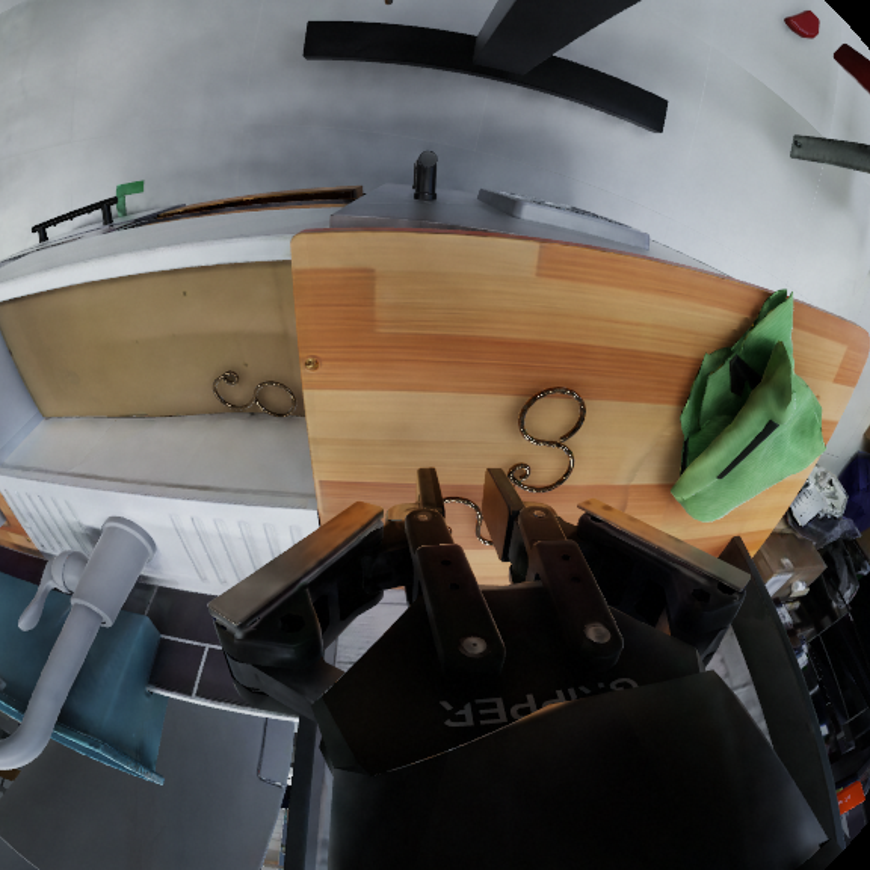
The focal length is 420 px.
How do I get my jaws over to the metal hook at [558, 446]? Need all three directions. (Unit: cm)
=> Estimate: 6.1 centimeters to the right, 0.0 centimeters up and 4.6 centimeters forward.
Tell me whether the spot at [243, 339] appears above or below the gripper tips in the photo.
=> The spot at [243, 339] appears above the gripper tips in the photo.
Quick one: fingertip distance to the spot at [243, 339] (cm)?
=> About 20.4 centimeters from the spot at [243, 339].
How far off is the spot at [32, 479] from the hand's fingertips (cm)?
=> The spot at [32, 479] is 34.0 centimeters away.
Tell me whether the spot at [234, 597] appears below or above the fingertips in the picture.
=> The spot at [234, 597] appears below the fingertips in the picture.
